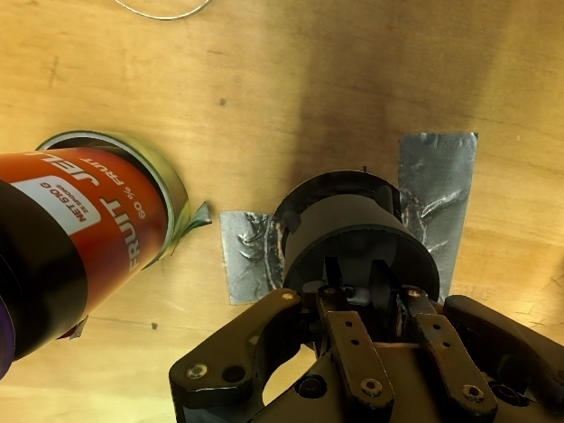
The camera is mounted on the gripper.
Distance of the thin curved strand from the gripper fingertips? Roughly 16.1 cm
